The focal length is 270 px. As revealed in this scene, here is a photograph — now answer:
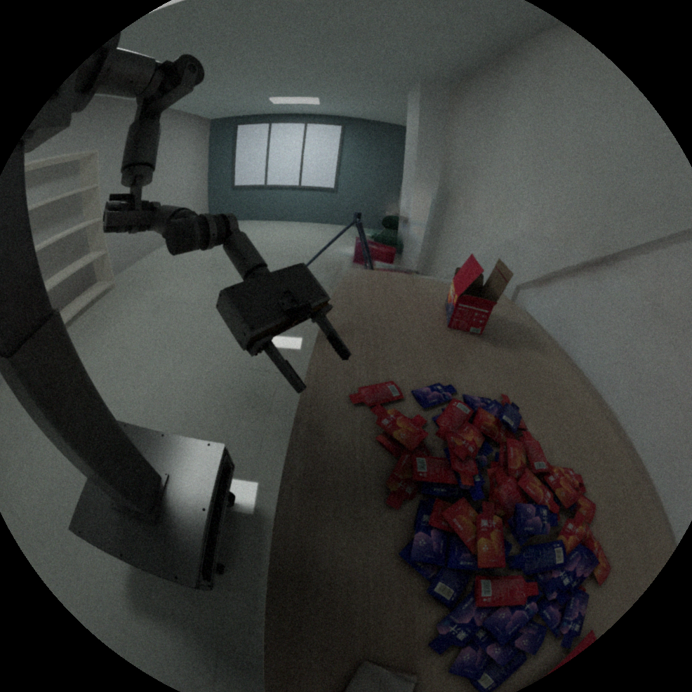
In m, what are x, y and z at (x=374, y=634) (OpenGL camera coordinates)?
(0.042, -0.440, -0.233)

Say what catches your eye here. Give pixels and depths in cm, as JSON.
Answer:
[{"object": "red pouch", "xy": [469, 446], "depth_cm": 48.8}, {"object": "blue pouch", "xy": [431, 551], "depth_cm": 33.3}, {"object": "red box", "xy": [466, 295], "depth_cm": 86.2}]

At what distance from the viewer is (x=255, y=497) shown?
3.426ft

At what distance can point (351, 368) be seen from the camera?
28.86 inches

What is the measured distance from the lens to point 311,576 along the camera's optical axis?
311mm

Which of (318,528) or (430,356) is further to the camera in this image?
(430,356)

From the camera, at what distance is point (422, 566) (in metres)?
0.324

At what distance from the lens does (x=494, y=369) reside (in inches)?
31.66

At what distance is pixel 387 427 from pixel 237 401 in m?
1.208

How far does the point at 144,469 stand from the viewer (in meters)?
0.562

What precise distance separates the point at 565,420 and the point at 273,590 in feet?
2.945

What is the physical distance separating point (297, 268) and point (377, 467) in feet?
1.338

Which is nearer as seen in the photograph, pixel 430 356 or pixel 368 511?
pixel 368 511

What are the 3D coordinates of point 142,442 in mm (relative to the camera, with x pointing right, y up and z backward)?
(-755, -360, -744)

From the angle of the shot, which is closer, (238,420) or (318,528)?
(318,528)

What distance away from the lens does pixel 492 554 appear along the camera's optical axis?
29.9cm

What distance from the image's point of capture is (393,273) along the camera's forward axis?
139.0 cm

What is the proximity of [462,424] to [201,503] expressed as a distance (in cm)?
78.1
